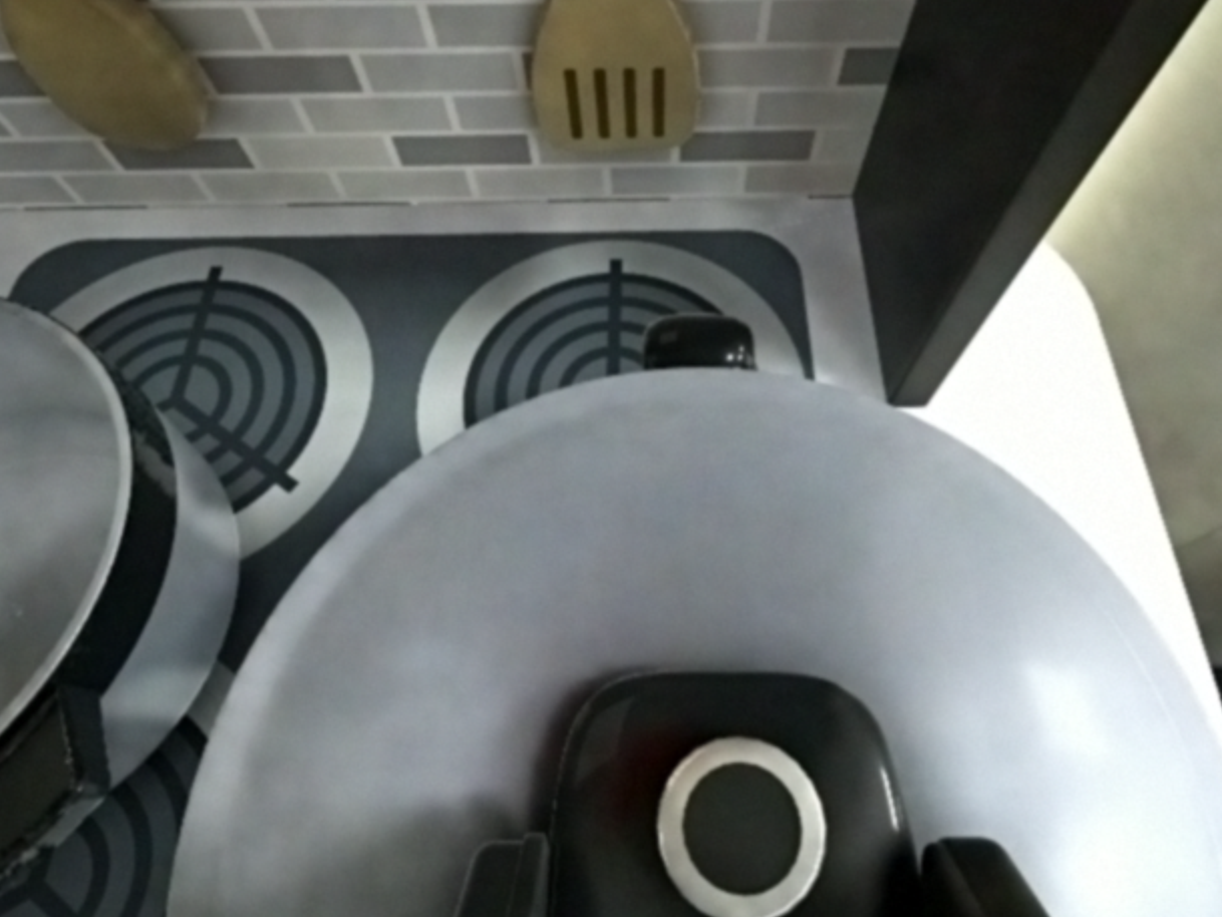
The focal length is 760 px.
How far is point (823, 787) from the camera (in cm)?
7.7
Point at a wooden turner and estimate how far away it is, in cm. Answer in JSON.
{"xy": [590, 69], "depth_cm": 20.5}
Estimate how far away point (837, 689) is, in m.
0.084
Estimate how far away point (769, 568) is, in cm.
9.7
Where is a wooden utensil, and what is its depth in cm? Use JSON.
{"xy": [155, 97], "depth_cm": 20.9}
